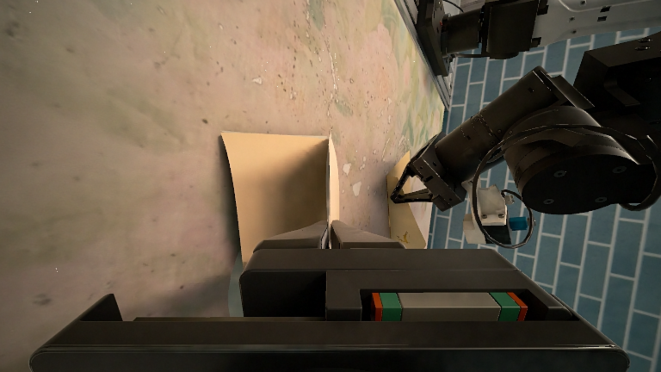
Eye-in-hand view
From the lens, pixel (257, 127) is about 15 cm away.
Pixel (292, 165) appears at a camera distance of 16 cm.
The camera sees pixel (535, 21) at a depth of 33 cm.
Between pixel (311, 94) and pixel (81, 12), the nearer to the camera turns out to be pixel (81, 12).
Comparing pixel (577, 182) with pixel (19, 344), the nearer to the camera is pixel (19, 344).
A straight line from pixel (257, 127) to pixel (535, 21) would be 44 cm long.
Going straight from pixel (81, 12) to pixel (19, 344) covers 12 cm.
